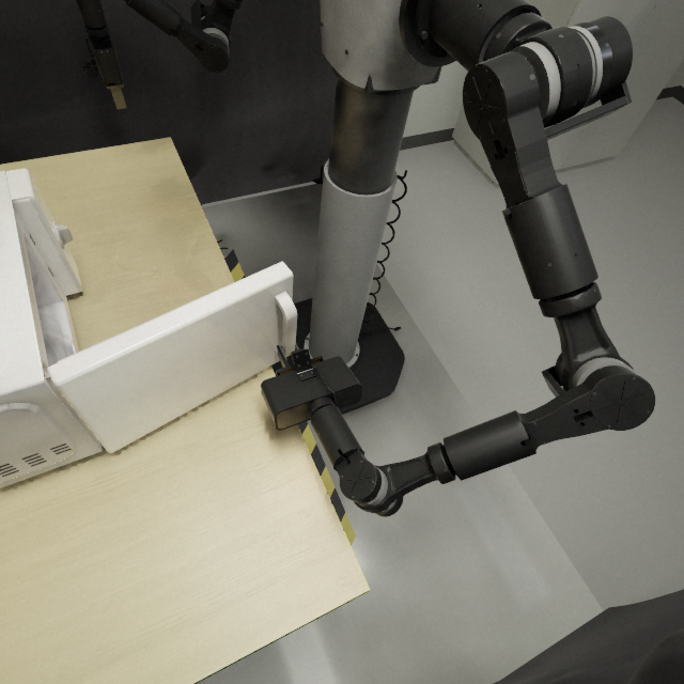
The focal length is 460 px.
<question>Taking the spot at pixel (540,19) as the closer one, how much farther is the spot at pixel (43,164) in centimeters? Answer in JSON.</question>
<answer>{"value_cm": 57.4}</answer>
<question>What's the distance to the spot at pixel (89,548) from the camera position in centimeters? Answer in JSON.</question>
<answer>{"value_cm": 69.8}</answer>
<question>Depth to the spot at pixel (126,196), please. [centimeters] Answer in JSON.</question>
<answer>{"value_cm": 112.1}</answer>
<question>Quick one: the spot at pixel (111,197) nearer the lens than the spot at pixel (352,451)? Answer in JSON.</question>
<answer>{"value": false}</answer>
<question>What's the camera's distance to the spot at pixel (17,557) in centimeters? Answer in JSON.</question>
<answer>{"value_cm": 68.2}</answer>
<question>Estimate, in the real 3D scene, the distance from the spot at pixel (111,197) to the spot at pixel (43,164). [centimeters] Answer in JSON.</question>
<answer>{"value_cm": 21.4}</answer>
